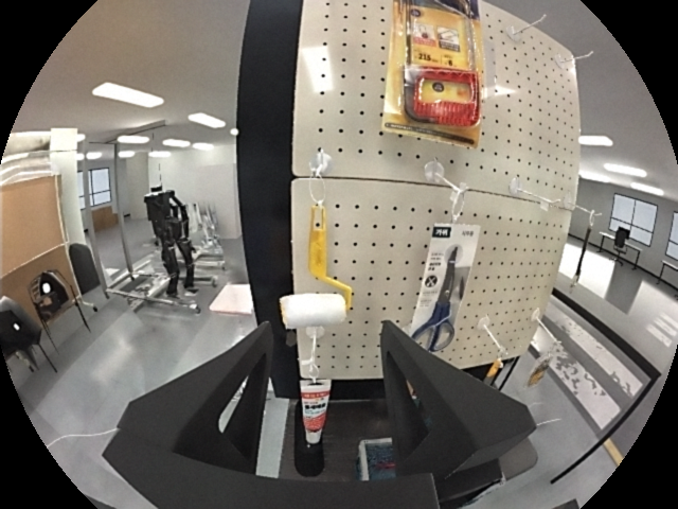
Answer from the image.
Q1. State how much farther from the camera the clear pack at [533, 375] is than the blue scissors at [432, 320]. [inches] Just the number.
A1. 3.0

Q2. Tell me the distance from the viewpoint to the white paint roller at [303, 308]. [inches] Just the number.
A2. 11.5

Q3. camera to the hacksaw at [441, 48] longer than camera to pixel [373, 39]? (Y/N)
A3. N

Q4. Please identify which of pixel [434, 278] and pixel [431, 228] is nearest the camera.
A4. pixel [434, 278]

Q5. How distant is the hacksaw at [441, 48] from pixel [373, 39] (inches)? Just the number.
A5. 4.5

Q6. Pixel [496, 352] further away than pixel [306, 161]? (Y/N)
A6. Y

Q7. Check whether the distance from the camera to pixel [513, 351] is below 11 inches. (Y/N)
A7. N

